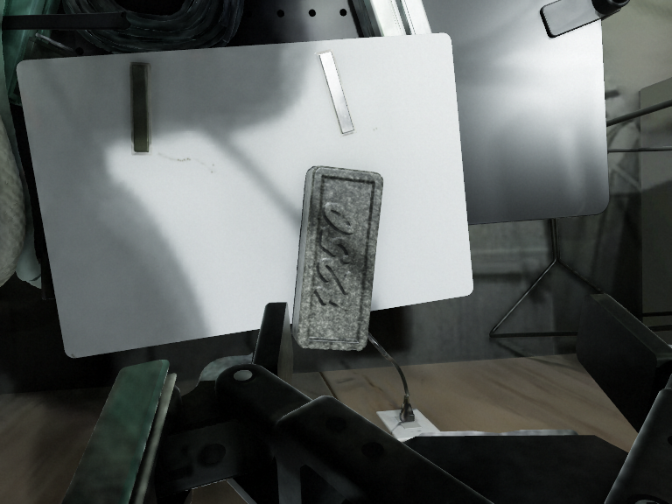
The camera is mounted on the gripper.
| the spot at (108, 367) depth | 132cm |
| the white board near (174, 181) depth | 37cm |
| the spot at (464, 375) depth | 133cm |
| the grey block near (352, 215) depth | 37cm |
| the spot at (593, 501) depth | 8cm |
| the spot at (589, 232) depth | 153cm |
